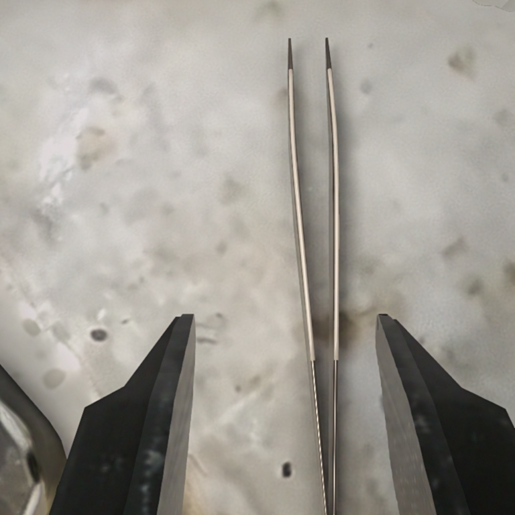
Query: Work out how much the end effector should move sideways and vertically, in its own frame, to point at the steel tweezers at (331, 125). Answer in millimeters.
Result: The sideways and vertical offset from the gripper's axis to the steel tweezers at (331, 125) is 16 mm right and 21 mm up.
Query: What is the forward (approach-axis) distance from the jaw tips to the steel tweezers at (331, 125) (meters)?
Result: To be level with the steel tweezers at (331, 125), the gripper must still advance 0.072 m.
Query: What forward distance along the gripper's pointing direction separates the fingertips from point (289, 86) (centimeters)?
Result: The axial distance from the jaws to point (289, 86) is 8.2 cm.
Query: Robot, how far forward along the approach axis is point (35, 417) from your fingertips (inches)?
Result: In the pointing direction, the distance still to close between the jaws and point (35, 417) is 0.6 in.
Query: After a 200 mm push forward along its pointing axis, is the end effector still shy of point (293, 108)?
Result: no
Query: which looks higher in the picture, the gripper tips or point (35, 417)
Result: The gripper tips are higher in the picture.
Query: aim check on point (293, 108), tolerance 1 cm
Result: no
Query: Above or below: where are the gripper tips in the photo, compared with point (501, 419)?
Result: The gripper tips appear above point (501, 419) in the photo.
